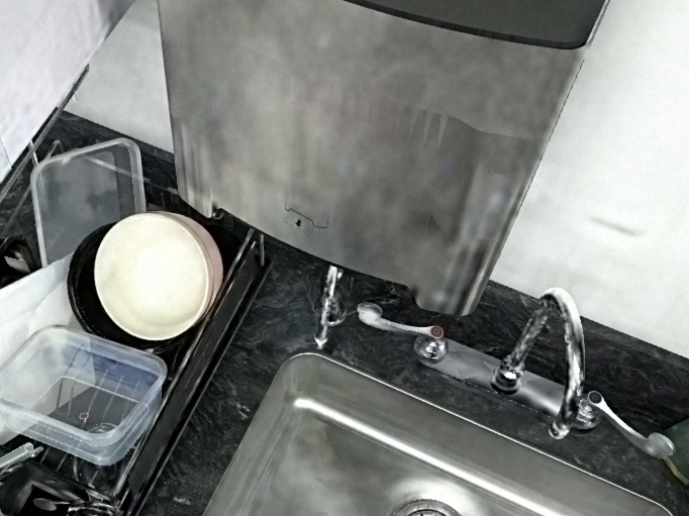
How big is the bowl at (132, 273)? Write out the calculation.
Actual size ~ 15.0 cm
Opposite edges: (153, 213), (153, 340)
Apparent size = 340 - 213 = 127 px
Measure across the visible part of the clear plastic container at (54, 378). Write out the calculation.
Actual size ~ 14.0 cm
Opposite edges: (51, 445), (95, 335)
Apparent size = sqrt((95 - 51)**2 + (445 - 335)**2) = 118 px
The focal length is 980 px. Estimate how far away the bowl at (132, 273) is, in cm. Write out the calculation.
Distance = focal length * actual size / apparent size = 980 * 15.0 / 127 = 115.7 cm
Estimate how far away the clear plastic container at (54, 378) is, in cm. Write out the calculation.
Distance = focal length * actual size / apparent size = 980 * 14.0 / 118 = 116.3 cm
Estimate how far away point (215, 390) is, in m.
1.28
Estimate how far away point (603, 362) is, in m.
1.23
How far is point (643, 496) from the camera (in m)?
1.20
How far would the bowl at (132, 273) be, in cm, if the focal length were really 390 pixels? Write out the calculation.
Distance = focal length * actual size / apparent size = 390 * 15.0 / 127 = 46.1 cm
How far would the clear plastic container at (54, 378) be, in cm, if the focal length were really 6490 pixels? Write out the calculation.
Distance = focal length * actual size / apparent size = 6490 * 14.0 / 118 = 770.0 cm
